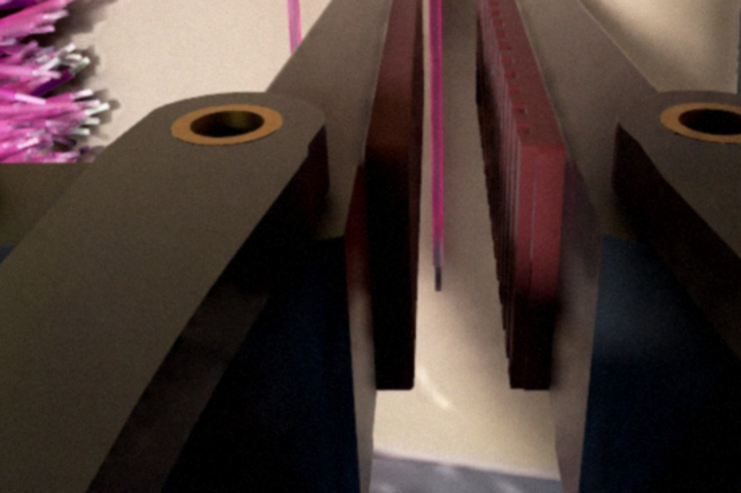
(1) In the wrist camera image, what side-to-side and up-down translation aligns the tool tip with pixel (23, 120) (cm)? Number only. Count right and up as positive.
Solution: (-8.6, -3.0)
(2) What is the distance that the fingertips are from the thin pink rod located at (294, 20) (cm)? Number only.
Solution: 4.5
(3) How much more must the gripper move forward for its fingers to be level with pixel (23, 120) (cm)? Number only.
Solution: 4.3
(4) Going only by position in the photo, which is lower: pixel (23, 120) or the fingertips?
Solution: pixel (23, 120)
